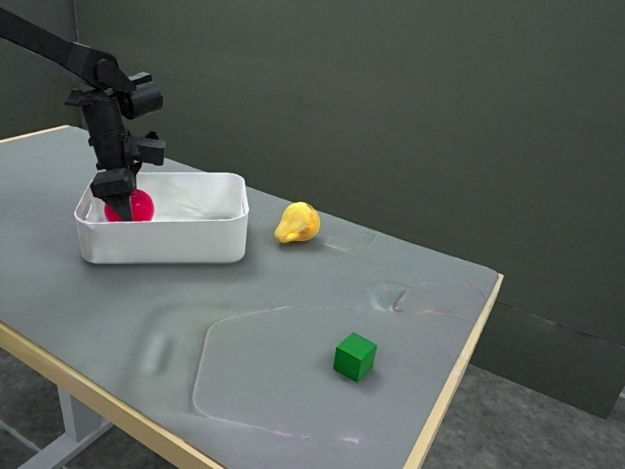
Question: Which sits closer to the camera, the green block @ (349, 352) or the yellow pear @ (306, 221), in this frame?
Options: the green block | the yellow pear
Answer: the green block

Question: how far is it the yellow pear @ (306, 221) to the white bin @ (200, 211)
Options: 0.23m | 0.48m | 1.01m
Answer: 0.23m

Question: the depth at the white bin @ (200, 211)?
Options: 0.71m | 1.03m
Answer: 1.03m

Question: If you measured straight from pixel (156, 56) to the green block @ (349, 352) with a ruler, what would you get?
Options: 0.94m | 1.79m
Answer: 1.79m

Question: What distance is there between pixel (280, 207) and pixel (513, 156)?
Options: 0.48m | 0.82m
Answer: 0.82m

